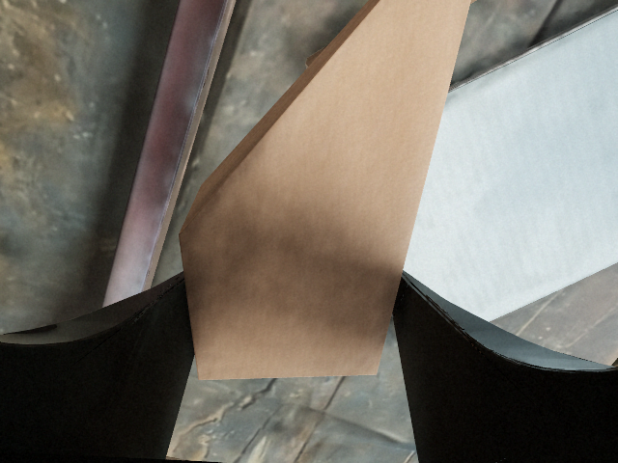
- spatial distance point 257,359 to the tapered wooden offcut at 280,247 (mm): 44
- spatial distance point 172,343 to point 424,132 (mm): 98
- spatial distance point 362,64 to point 616,207 (mm): 256
- spatial distance point 568,192 to point 260,332 (mm): 236
- depth reading for the tapered wooden offcut at 280,247 (mm): 120
- measured depth of point 616,207 (mm): 266
- sensor-to-point 172,343 distance (mm): 115
